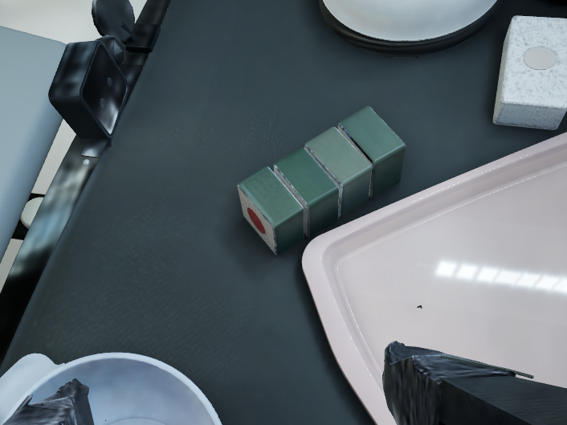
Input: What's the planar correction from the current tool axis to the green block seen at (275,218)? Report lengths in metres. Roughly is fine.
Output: It's 0.05 m right and 0.04 m down.
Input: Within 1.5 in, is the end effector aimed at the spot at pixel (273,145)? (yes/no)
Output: No.
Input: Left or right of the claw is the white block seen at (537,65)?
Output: I'm going with right.
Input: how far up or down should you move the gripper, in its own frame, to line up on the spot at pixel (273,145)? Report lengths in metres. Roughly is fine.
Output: The TCP, moving up or down in the tool frame to center on the spot at pixel (273,145), needs to go 0.02 m down.
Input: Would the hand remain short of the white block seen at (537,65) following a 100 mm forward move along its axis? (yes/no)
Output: Yes.
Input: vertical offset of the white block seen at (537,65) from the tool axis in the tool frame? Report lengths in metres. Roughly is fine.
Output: You'd move 0.03 m up.
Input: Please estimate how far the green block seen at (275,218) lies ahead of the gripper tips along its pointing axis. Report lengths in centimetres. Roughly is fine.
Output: About 20 cm, forward only.
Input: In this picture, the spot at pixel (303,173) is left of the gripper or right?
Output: Right, as far as I can tell.
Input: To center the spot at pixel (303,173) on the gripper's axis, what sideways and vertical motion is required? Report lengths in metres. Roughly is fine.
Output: Move the gripper 0.07 m right and 0.02 m down.
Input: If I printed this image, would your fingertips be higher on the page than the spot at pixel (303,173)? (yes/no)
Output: No.
